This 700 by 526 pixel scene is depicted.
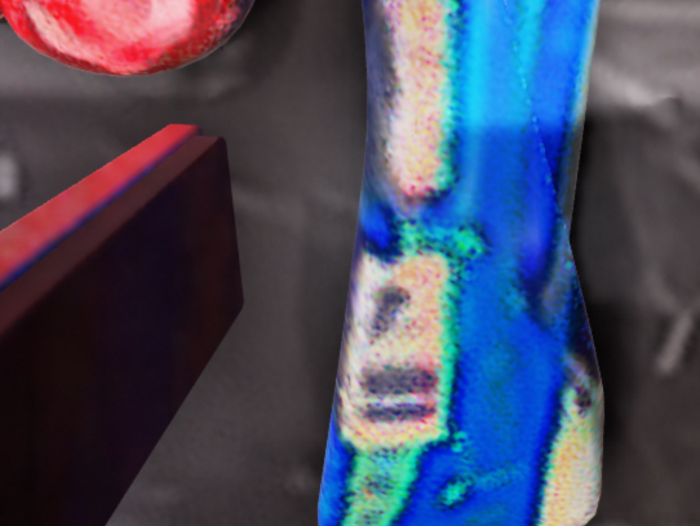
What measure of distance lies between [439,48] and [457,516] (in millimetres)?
67

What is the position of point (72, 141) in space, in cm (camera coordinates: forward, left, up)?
(11.8, 4.1, 1.8)

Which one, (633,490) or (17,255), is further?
(633,490)

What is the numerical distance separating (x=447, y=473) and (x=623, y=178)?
0.051 metres

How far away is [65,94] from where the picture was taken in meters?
0.116

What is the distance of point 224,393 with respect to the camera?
4.86 inches

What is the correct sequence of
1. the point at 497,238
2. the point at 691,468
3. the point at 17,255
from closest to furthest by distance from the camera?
the point at 17,255 < the point at 497,238 < the point at 691,468

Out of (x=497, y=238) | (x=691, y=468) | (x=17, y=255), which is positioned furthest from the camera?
(x=691, y=468)

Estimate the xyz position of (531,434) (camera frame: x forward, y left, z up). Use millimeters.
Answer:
(104, -26, -24)

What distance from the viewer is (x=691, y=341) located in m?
0.113

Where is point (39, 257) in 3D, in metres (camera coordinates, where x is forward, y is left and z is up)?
(0.057, 0.022, 0.001)

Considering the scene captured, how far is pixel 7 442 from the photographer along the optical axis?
50mm

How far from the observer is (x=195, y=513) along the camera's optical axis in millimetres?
128

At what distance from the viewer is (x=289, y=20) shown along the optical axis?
11.0 cm

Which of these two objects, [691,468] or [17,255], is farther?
[691,468]

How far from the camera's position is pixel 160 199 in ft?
0.222

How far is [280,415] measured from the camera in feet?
0.404

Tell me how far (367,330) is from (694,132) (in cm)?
5.8

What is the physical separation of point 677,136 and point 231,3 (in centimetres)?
6.7

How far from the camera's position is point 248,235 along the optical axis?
118 mm

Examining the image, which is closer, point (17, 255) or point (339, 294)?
point (17, 255)

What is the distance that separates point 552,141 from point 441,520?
57 millimetres

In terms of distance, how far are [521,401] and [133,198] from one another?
0.060 metres
